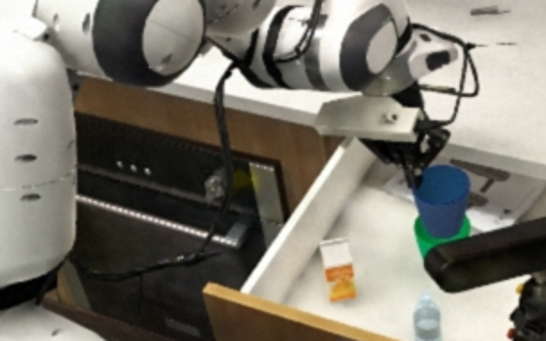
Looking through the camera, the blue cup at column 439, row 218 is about 4.5 feet away.
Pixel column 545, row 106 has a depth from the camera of 4.8 feet.
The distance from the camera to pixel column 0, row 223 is 2.7 feet.
